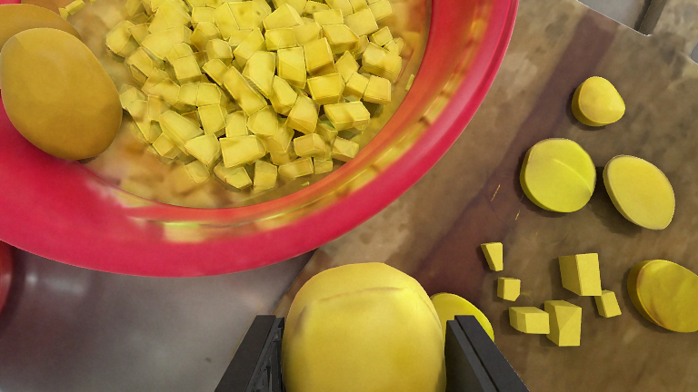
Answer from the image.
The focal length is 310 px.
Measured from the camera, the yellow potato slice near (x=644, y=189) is 22.4 cm away.
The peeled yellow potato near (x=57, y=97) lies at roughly 18.1 cm from the camera.
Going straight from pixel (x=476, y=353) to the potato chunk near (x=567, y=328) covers 18.0 cm.
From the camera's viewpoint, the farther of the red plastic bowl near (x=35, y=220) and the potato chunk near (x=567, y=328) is the potato chunk.
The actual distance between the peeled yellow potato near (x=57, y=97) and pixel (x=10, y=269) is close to 19.5 cm.
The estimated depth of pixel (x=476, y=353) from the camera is 8.5 cm.
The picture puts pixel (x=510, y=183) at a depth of 24.4 cm.
